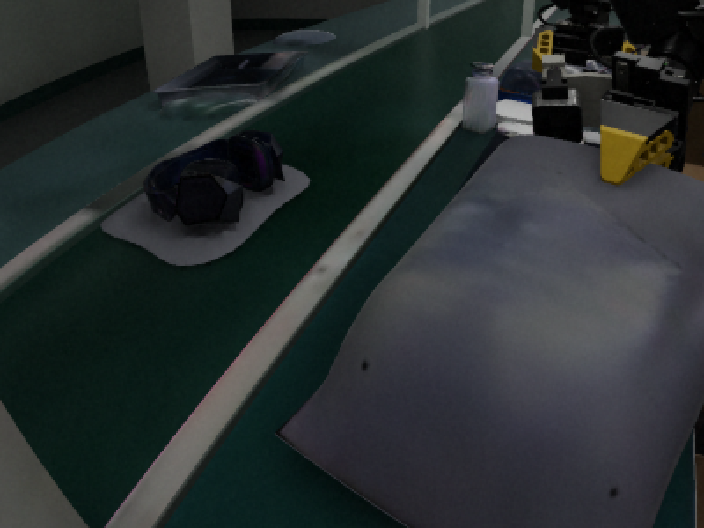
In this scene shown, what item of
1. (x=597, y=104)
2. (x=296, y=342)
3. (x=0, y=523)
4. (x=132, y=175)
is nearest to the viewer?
(x=0, y=523)

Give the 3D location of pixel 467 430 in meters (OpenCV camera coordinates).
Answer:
(0.064, 0.094, 0.303)

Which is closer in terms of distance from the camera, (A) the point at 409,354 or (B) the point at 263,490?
(A) the point at 409,354

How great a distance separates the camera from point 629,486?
25.4 cm

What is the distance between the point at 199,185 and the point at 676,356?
0.585 m

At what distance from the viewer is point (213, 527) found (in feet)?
1.250

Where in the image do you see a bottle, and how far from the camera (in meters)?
(483, 97), 0.975 meters

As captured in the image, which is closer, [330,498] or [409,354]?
[409,354]

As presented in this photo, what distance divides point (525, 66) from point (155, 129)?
2.626 ft

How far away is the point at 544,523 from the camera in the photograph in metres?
0.272

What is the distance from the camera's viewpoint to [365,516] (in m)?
0.386

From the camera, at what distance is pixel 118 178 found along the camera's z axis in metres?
0.916

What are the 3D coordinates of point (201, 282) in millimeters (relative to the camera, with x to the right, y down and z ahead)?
(-178, 21, 651)

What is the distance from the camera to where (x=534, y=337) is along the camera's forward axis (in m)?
0.299

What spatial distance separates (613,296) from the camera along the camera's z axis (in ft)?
0.987

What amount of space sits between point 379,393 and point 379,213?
424 millimetres

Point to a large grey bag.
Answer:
(576, 293)

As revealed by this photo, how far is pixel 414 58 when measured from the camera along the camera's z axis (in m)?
1.556

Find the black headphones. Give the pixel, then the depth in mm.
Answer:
(224, 166), 717 mm

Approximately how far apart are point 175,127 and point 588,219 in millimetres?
969
